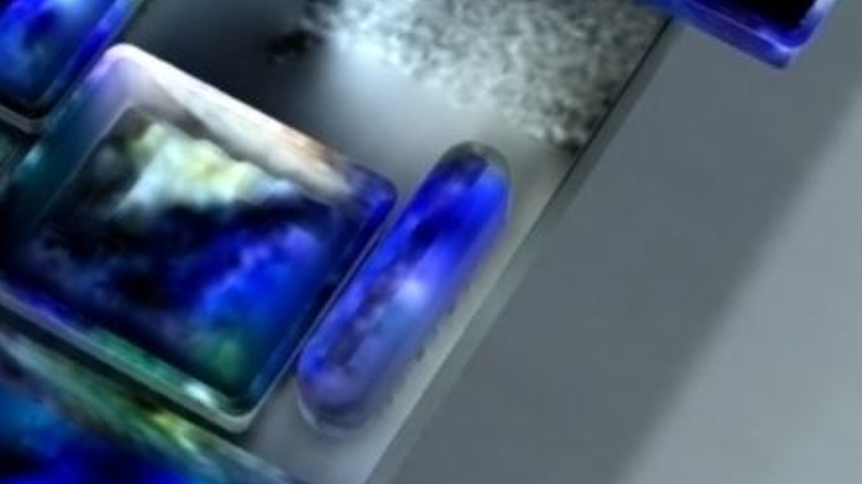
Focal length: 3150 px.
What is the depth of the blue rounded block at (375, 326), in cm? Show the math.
Actual span ~ 9.6 cm
Opposite edges: (309, 422), (499, 152)
Span in pixels = sqrt((499 - 309)**2 + (422 - 152)**2) = 330 px
Depth = focal length * actual span / span in pixels = 3150 * 9.6 / 330 = 91.6 cm
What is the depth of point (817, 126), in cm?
183.4
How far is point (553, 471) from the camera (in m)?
1.720
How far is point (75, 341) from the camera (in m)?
0.906
